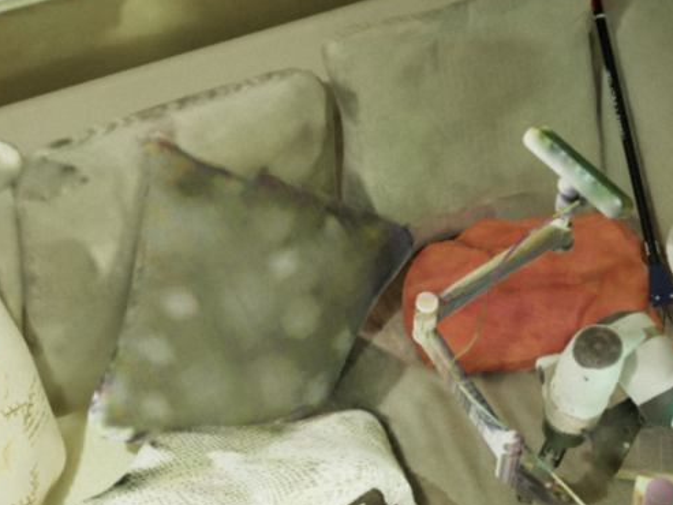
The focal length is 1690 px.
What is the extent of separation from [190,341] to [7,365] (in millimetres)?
291

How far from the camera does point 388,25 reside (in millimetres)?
2769

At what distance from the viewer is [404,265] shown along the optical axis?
3.06 meters

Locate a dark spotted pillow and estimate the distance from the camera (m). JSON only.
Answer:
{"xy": [235, 266], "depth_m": 2.702}

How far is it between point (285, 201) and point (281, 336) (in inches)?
8.66

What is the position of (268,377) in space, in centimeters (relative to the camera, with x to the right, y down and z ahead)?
(-11.1, 20.4, 276.0)

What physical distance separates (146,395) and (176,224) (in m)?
0.27

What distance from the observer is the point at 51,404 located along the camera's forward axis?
2791mm

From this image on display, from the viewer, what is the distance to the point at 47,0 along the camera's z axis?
114.38 inches

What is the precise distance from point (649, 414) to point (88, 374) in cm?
92.5

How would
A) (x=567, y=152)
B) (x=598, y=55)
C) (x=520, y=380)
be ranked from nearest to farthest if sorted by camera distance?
(x=567, y=152)
(x=520, y=380)
(x=598, y=55)

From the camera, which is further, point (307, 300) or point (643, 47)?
point (643, 47)

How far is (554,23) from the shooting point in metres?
2.86

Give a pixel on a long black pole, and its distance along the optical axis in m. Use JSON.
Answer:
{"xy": [657, 296], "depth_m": 2.909}

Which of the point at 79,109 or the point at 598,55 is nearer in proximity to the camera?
the point at 79,109

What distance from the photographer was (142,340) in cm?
267.0

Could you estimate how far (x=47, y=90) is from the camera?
308.0 centimetres

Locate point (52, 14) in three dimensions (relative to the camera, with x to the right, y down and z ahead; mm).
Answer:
(-496, -416, 2957)

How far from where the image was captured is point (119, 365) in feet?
8.76
